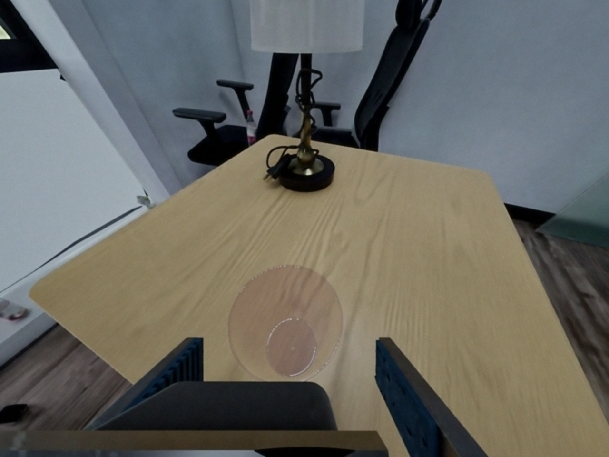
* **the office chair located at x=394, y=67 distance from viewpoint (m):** 0.921
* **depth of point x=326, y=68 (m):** 1.271
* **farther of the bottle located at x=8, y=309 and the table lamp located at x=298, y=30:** bottle
